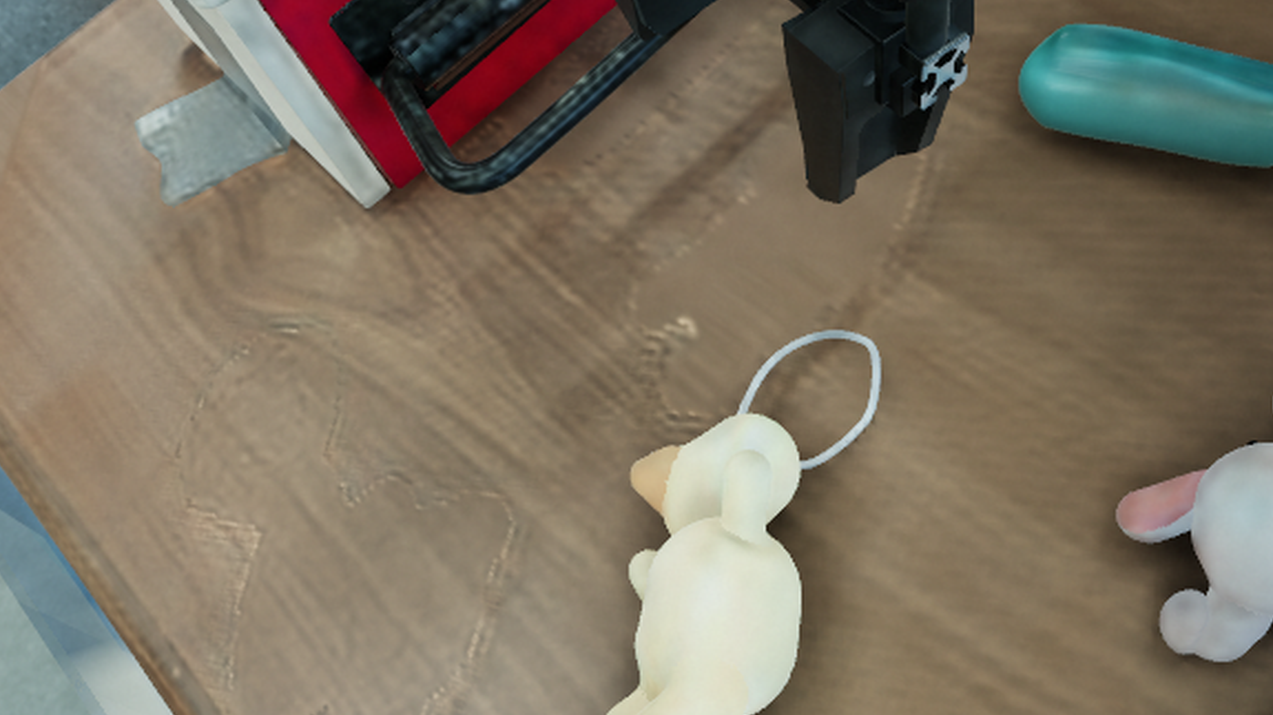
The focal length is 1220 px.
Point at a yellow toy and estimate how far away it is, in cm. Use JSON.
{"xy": [702, 647], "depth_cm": 25.3}
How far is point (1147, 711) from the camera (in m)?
0.253
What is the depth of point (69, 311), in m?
0.394
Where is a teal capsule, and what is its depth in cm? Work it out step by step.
Position in the image: (1265, 120)
Opposite edges: (1159, 150), (1181, 42)
Apparent size = sqrt((1181 - 1159)^2 + (150 - 42)^2) = 110 px
True size: about 2.7 cm
Distance from the camera = focal length * true size / apparent size = 1220 * 2.7 / 110 = 29.9 cm
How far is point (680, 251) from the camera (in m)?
0.343
